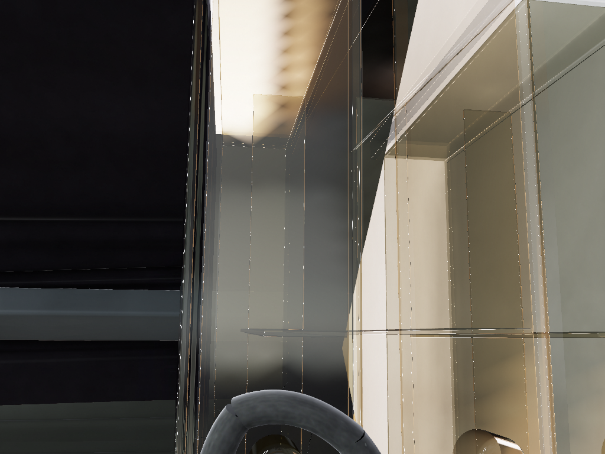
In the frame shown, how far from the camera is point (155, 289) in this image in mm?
1488

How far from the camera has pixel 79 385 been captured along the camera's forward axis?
1.363 meters

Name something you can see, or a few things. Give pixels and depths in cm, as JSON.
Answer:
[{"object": "black ring", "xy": [233, 424], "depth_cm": 9.4}]

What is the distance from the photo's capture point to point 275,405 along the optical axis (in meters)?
0.094

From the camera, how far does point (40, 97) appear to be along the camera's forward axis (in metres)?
1.175

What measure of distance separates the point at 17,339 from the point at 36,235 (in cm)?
22.4

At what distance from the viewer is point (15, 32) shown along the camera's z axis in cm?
107.2

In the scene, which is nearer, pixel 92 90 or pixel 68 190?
pixel 92 90

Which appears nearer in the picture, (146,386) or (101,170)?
(101,170)

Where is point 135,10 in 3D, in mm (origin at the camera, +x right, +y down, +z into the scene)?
(-283, -368, 1074)

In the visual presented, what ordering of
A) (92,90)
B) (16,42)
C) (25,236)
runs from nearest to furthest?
(16,42)
(92,90)
(25,236)

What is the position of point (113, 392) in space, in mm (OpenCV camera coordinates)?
(-410, 359, 1370)

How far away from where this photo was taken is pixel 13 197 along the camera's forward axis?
4.258 feet

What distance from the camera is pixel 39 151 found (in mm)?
1244

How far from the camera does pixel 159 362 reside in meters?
1.412

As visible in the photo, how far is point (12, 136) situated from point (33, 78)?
13.1cm

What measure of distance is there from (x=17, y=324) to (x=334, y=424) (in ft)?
4.518

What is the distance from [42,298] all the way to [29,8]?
23.49 inches
